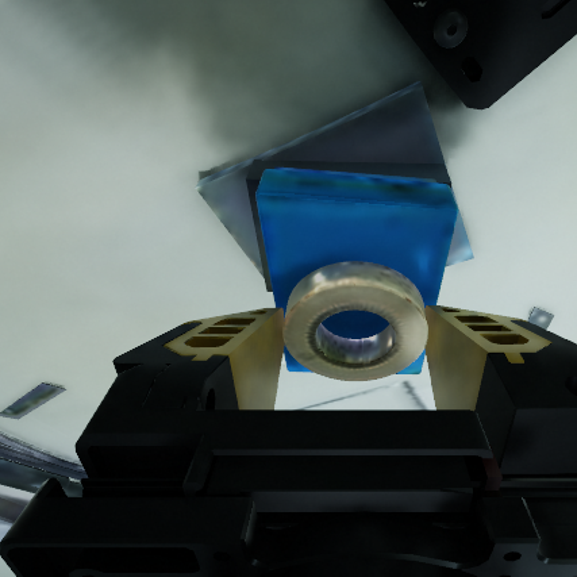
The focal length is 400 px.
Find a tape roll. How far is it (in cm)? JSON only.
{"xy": [393, 352], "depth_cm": 15.3}
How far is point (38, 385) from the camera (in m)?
0.325
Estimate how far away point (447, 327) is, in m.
0.123
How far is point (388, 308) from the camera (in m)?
0.137
